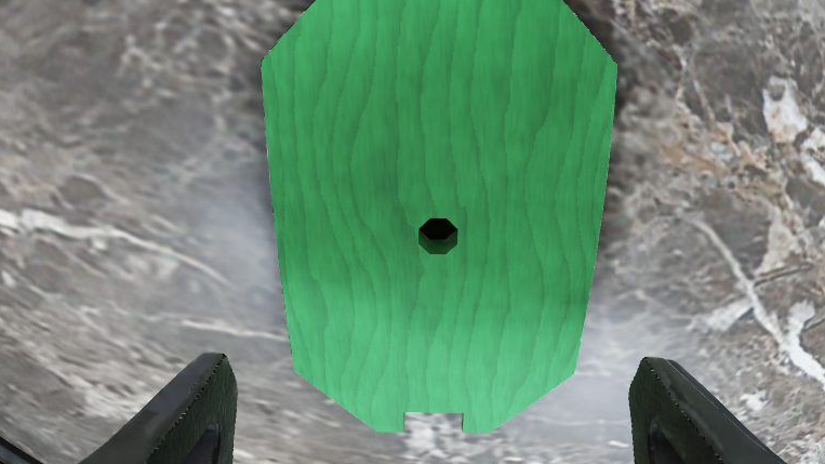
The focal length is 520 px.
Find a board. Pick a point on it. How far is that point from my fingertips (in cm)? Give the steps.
Where the fingertips would meet: at (440, 379), depth ≈ 10.3 cm
Board: at (345, 118), depth ≈ 9.8 cm
Forward = object depth - fingertip depth = 9.8 - 10.3 = -0.5 cm
Right of the fingertips ≈ -1.9 cm
Down from the fingertips ≈ -5.2 cm
Straight-line distance = sqrt(forward^2 + right^2 + down^2) = sqrt((-0.5)^2 + (-1.9)^2 + (-5.2)^2) = 5.6 cm
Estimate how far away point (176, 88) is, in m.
0.105
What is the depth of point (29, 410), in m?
0.152
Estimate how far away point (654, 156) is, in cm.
10.7
